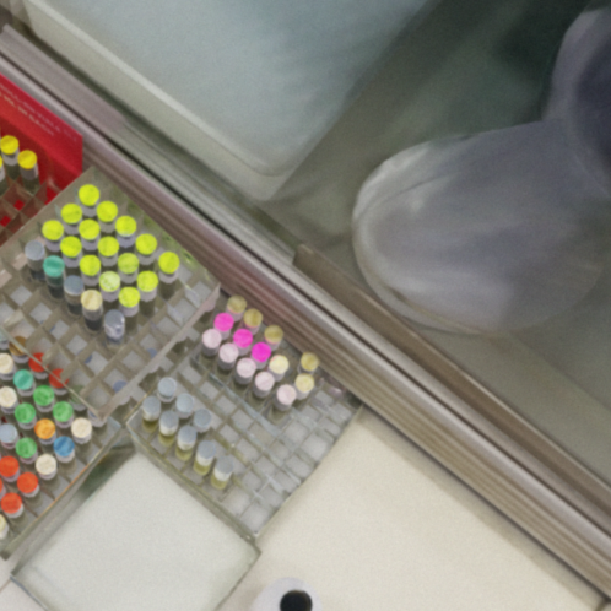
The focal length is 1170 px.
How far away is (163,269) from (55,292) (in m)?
0.092

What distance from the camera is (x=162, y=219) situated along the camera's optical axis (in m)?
0.967

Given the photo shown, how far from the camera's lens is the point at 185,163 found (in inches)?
37.42

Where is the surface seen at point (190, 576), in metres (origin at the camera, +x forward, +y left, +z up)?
(0.975, 0.097, -0.228)

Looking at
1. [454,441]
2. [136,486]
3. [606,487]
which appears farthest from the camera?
[136,486]

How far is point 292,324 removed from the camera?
3.140 feet

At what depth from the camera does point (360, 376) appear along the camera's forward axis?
3.106 feet

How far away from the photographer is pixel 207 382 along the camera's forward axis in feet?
3.393

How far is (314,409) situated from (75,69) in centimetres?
35.3

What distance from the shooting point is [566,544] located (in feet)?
3.058

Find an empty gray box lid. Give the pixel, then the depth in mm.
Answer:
(120, 526), 981 mm

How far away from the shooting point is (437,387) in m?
0.909

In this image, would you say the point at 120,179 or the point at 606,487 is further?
the point at 120,179

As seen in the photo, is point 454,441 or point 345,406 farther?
point 345,406

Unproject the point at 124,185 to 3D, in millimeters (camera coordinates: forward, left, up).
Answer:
(966, 149, 98)

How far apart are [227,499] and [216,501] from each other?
3.1cm

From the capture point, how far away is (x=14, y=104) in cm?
96.6

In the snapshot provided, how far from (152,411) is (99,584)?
156 millimetres
